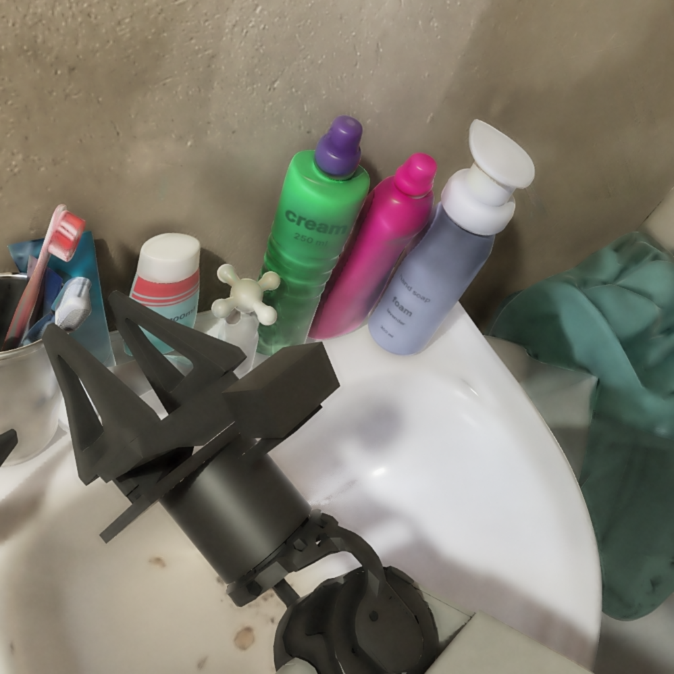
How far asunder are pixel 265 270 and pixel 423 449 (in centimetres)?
24.7

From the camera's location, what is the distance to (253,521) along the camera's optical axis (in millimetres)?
327

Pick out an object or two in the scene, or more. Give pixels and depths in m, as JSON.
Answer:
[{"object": "pink toothbrush", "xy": [62, 220], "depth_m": 0.370}, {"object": "pump bottle", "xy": [425, 268], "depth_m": 0.518}, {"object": "white tap knob", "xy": [248, 289], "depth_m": 0.456}]

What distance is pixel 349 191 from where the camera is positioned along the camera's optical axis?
43.5 centimetres

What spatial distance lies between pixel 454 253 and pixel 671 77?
0.941ft

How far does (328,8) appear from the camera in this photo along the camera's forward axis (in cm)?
37.7

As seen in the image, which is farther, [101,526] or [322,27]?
[101,526]

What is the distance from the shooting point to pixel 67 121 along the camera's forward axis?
359mm

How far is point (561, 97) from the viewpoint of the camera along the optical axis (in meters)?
0.55

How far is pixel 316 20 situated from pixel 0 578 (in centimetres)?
37.6

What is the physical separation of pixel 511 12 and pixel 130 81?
249 mm

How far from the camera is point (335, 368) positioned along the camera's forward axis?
575 mm

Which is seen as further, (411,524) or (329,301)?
(411,524)

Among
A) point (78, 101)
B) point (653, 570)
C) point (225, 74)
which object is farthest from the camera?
point (653, 570)

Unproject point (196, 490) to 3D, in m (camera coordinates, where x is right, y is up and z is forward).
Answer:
(-0.067, -0.073, 0.327)

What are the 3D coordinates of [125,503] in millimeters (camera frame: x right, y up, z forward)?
(-158, -124, 514)

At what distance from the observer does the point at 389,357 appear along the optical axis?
59.8 cm

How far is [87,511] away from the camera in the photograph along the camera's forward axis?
488 mm
